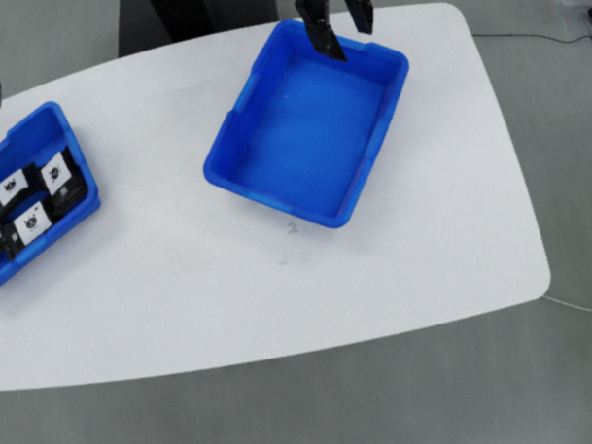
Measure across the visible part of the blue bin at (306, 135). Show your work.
Actual size ≈ 24.1 cm
Edge pixels: (241, 92), (380, 148)
Size in the image = √((380 − 241)² + (148 − 92)²) = 150 px
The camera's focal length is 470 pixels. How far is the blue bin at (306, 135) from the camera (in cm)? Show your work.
Distance = focal length × actual size ÷ size in the image = 470 × 24.1 ÷ 150 = 75.5 cm
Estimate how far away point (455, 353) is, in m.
1.40
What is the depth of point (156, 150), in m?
0.79
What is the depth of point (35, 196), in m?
0.77
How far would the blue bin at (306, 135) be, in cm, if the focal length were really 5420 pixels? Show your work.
Distance = focal length × actual size ÷ size in the image = 5420 × 24.1 ÷ 150 = 870.8 cm
